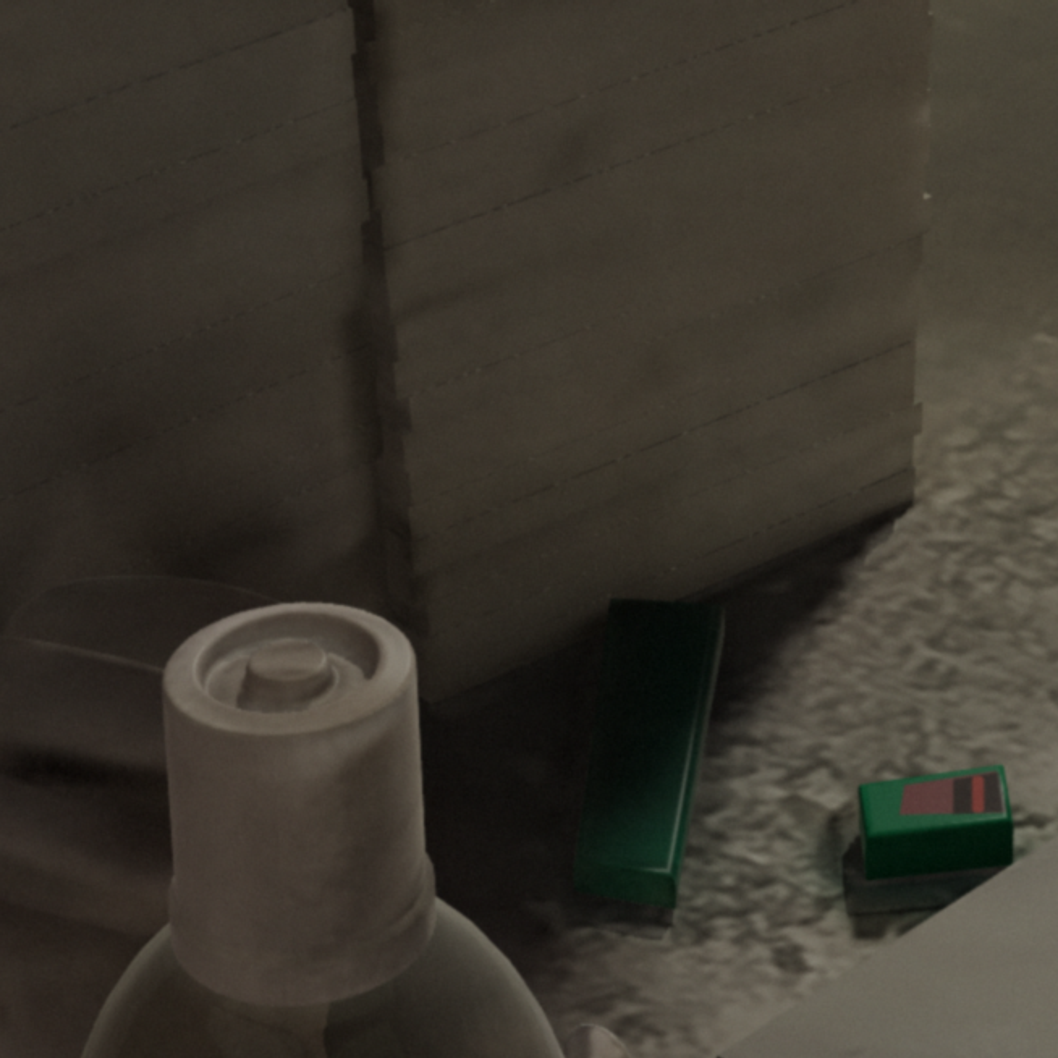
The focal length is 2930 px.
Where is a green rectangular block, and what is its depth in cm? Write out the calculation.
Location: (652, 735)
Opposite edges: (590, 742), (701, 757)
Size in the image = √((701 − 590)² + (757 − 742)²) = 112 px
Physical size ≈ 2.5 cm
Distance = focal length × physical size ÷ size in the image = 2930 × 2.5 ÷ 112 = 65.4 cm
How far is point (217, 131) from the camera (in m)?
0.576
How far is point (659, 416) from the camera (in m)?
0.687
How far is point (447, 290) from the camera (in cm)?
63.4
